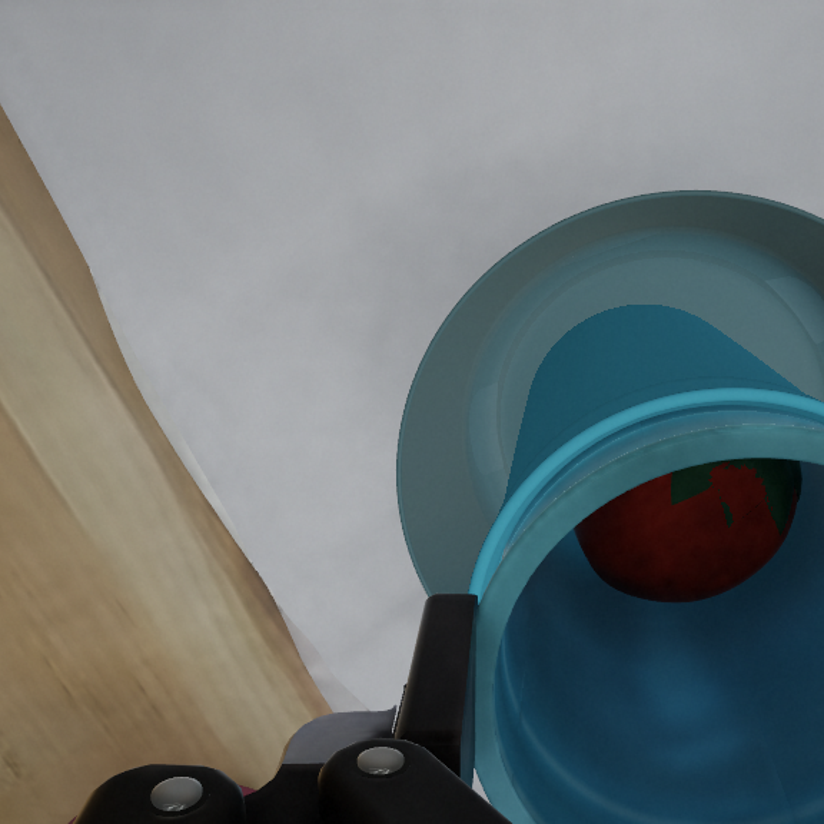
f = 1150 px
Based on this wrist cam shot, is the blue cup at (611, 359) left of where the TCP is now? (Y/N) Y.
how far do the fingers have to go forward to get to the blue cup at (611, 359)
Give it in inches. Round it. Roughly 2 in.
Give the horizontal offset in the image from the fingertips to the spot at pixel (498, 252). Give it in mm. 40 mm left.
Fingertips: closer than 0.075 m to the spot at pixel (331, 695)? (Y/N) N.
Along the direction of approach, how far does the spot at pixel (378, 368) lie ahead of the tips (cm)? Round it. Roughly 12 cm.
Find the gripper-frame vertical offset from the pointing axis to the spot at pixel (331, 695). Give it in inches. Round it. 3 in down.
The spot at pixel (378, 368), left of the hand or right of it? Left.
